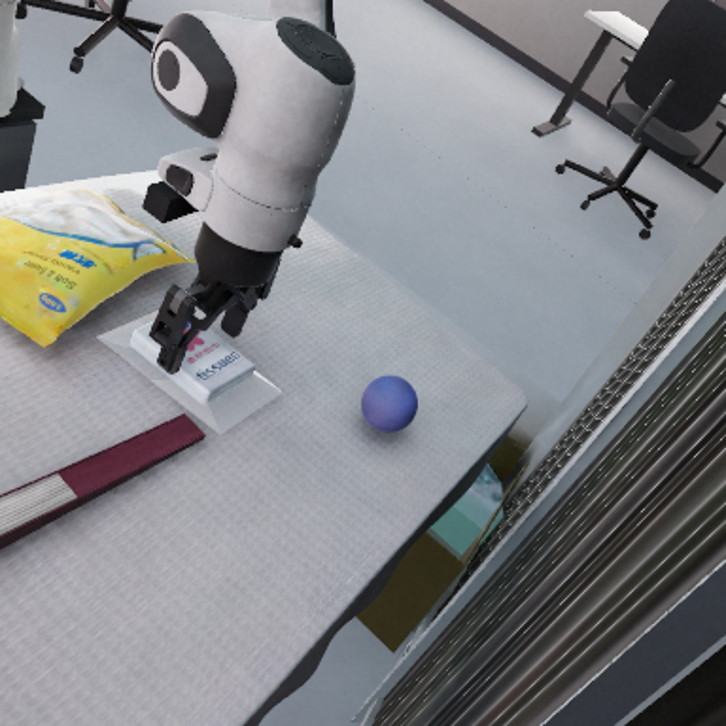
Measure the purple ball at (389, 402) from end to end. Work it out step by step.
Actual size ~ 6.0 cm
Edges: (368, 424), (409, 383)
Apparent size = sqrt((409 - 368)**2 + (424 - 383)**2) = 58 px
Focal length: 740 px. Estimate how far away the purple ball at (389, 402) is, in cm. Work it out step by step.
Distance = focal length * actual size / apparent size = 740 * 6.0 / 58 = 76.6 cm
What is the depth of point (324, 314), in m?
0.919
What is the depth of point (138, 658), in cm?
52.0
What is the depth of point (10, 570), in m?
0.527
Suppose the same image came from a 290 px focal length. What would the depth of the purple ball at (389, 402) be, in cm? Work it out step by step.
Distance = focal length * actual size / apparent size = 290 * 6.0 / 58 = 30.0 cm
